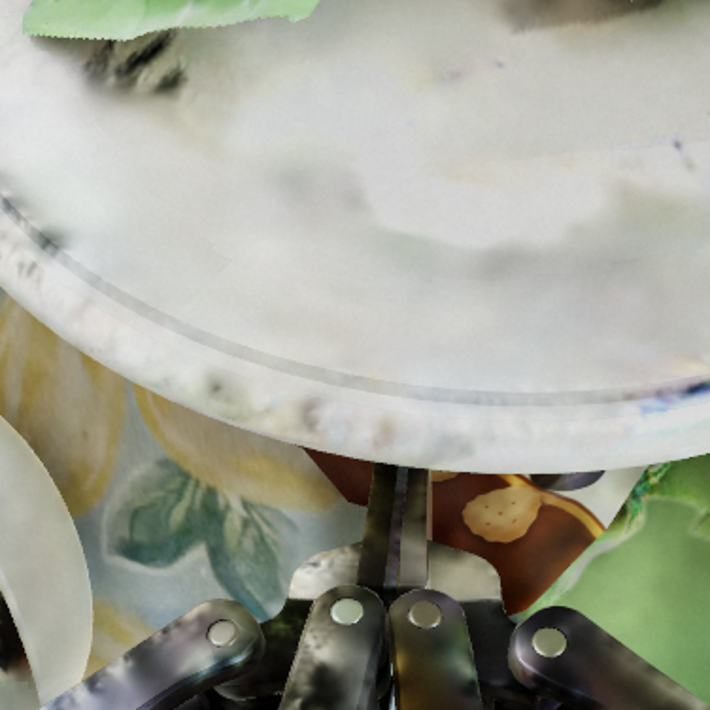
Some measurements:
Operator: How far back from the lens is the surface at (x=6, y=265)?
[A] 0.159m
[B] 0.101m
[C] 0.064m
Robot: [B] 0.101m
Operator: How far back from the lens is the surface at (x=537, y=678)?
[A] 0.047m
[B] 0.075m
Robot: [B] 0.075m
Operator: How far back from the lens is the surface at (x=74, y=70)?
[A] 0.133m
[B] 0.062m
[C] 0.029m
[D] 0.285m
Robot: [A] 0.133m
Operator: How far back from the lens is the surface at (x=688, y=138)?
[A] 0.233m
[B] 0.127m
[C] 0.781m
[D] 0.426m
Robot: [B] 0.127m
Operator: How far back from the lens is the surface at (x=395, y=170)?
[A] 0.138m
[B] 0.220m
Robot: [A] 0.138m
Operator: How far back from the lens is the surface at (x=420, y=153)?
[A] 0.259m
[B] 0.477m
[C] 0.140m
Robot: [C] 0.140m
